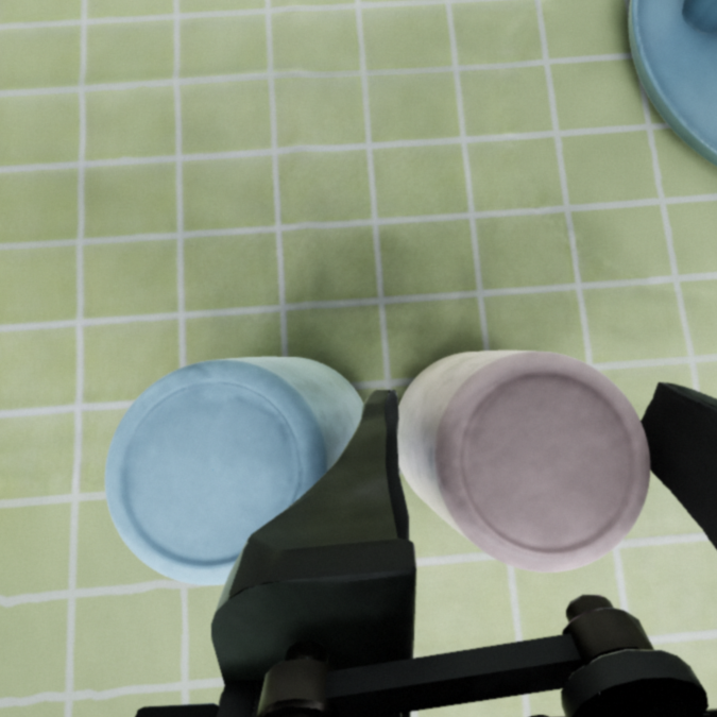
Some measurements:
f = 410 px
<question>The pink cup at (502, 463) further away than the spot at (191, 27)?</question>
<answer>no</answer>
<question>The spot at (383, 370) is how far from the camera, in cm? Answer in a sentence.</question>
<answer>In camera coordinates, the spot at (383, 370) has a depth of 19.1cm.</answer>
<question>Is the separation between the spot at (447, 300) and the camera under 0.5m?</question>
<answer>yes</answer>
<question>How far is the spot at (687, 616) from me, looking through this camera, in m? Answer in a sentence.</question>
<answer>Along the camera's viewing axis, the spot at (687, 616) is 0.172m out.</answer>
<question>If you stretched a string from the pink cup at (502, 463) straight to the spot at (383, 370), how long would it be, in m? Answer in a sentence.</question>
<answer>distance from the pink cup at (502, 463) to the spot at (383, 370) is roughly 0.092m</answer>
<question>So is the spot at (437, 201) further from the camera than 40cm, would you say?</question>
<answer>no</answer>
